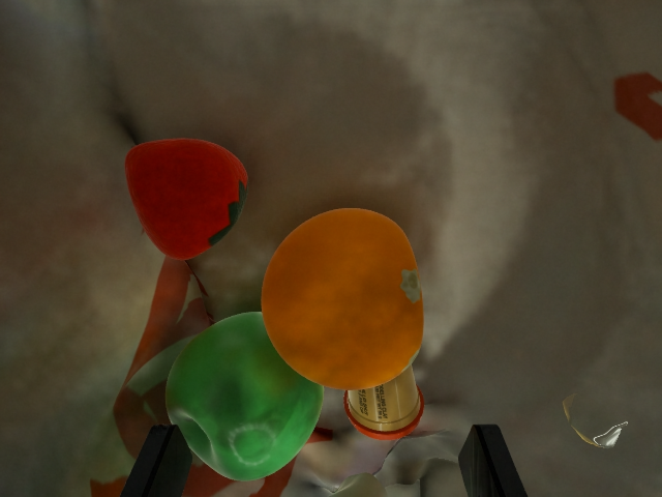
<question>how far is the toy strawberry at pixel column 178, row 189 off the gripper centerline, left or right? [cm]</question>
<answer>left by 4.6 cm</answer>
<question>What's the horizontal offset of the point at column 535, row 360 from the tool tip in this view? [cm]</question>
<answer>right by 13.2 cm</answer>
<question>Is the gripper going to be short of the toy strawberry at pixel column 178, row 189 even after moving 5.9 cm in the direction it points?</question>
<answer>no</answer>
